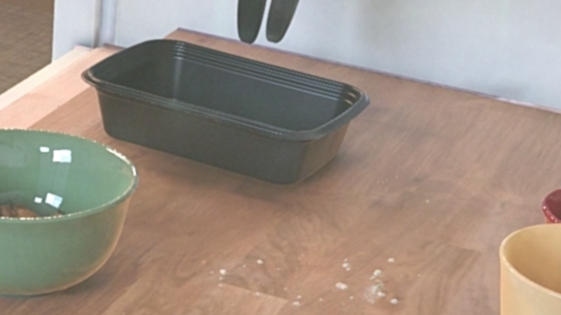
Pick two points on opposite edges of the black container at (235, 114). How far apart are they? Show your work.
Real span ~ 22.0 cm
Opposite edges: (80, 74), (342, 142)
Apparent span = sqrt((342 - 80)**2 + (142 - 74)**2) = 271 px
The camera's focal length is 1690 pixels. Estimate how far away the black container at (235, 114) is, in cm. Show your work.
Depth = focal length * real span / apparent span = 1690 * 22.0 / 271 = 137.2 cm
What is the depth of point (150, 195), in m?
1.300
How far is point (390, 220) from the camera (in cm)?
131.0
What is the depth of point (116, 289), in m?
1.152
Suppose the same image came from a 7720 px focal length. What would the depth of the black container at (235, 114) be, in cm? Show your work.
Depth = focal length * real span / apparent span = 7720 * 22.0 / 271 = 626.7 cm
